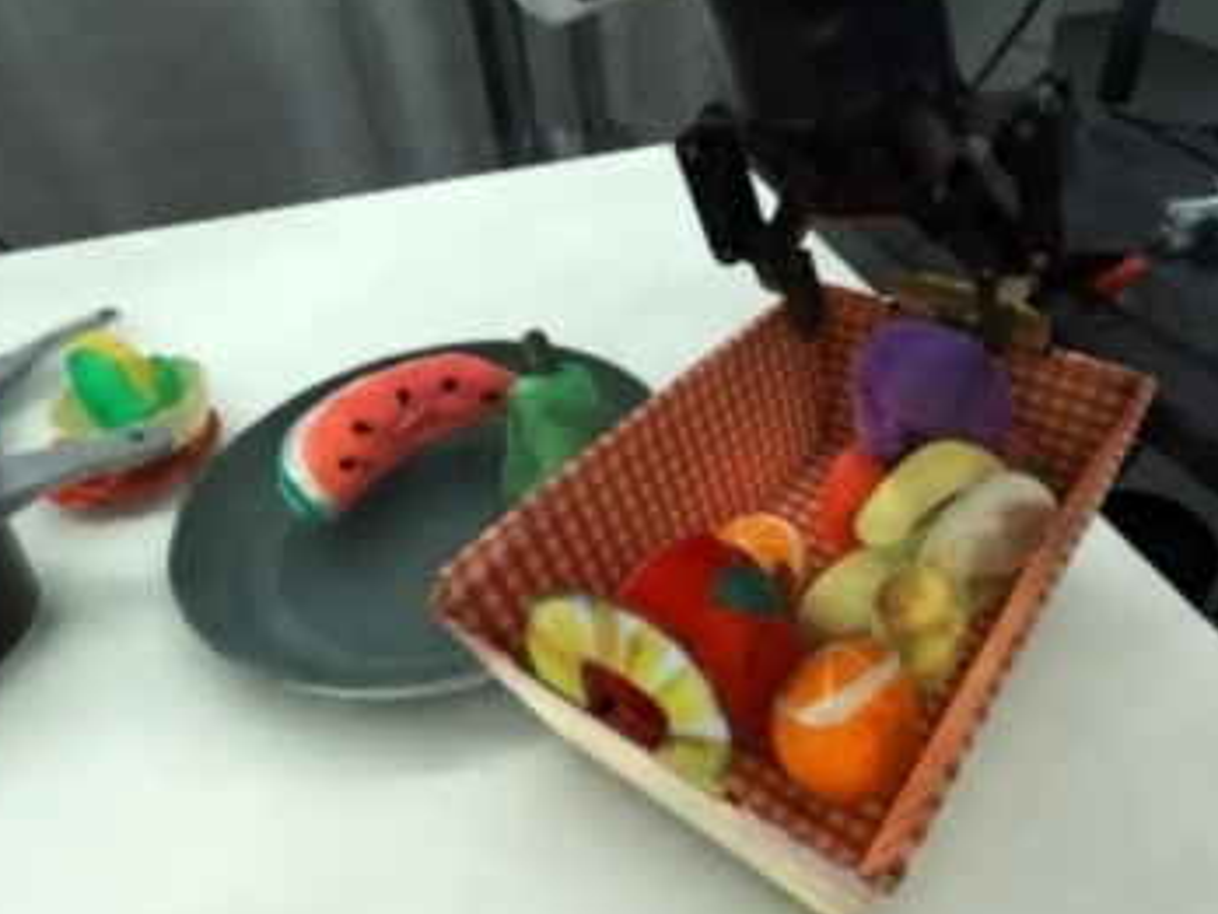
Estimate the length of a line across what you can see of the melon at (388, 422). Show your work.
Real size ≈ 12.0 cm
Edge pixels: (282, 490), (486, 361)
Apparent size = √((486 - 282)² + (490 - 361)²) = 241 px
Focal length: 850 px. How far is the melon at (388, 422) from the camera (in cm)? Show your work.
Depth = focal length · real size / apparent size = 850 · 12.0 / 241 = 42.3 cm
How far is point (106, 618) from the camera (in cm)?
41.5
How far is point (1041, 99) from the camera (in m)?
0.257
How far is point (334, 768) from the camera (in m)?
0.351
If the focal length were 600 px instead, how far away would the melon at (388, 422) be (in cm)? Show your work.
Depth = focal length · real size / apparent size = 600 · 12.0 / 241 = 29.9 cm
